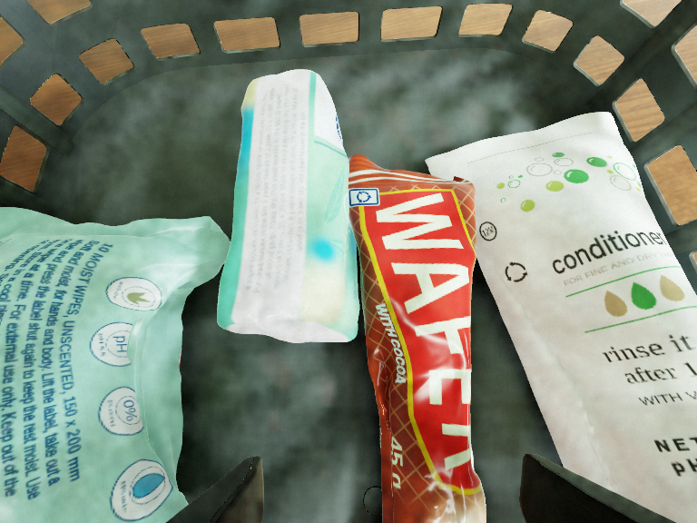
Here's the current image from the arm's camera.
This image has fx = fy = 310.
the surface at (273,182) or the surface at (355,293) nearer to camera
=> surface at (273,182)
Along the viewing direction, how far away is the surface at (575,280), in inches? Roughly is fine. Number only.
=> 4
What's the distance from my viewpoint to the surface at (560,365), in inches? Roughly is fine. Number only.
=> 4
